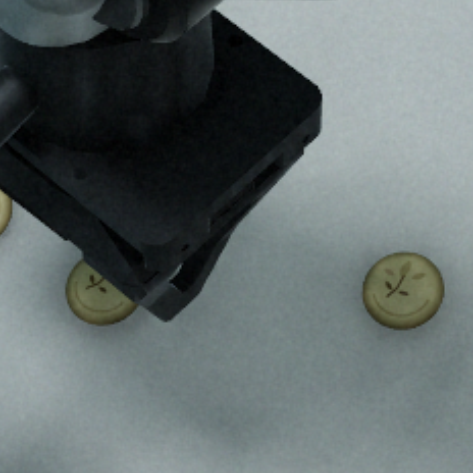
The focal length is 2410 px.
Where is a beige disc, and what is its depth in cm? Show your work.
Position in the image: (400, 286)
Edges: (363, 290), (444, 290)
Size in pixels = 444 - 363 = 81 px
Real size ~ 2.5 cm
Distance = focal length * real size / size in pixels = 2410 * 2.5 / 81 = 74.4 cm
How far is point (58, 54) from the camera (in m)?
0.588
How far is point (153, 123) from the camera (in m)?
0.616
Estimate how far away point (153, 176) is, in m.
0.616
